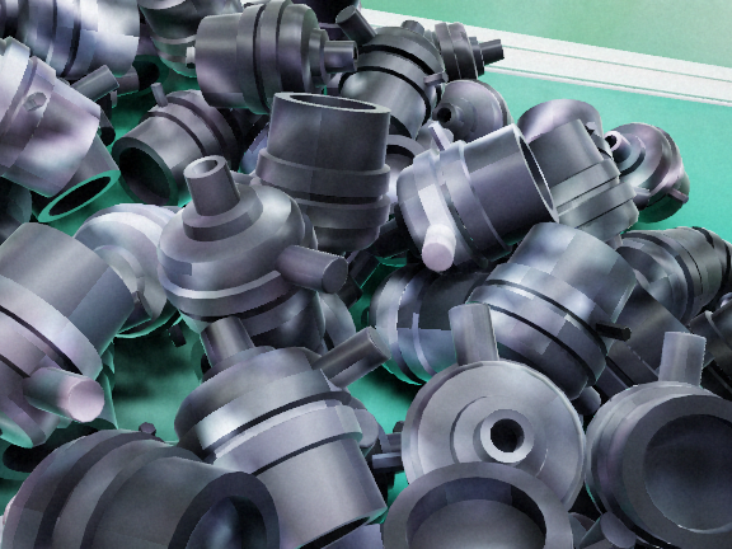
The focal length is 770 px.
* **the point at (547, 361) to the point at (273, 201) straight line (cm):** 7
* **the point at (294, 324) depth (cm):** 16
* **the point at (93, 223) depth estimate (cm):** 18
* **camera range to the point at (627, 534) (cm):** 15
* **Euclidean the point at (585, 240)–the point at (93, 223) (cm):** 11
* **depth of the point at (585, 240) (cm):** 17
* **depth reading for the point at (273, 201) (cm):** 16
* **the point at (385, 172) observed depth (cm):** 18
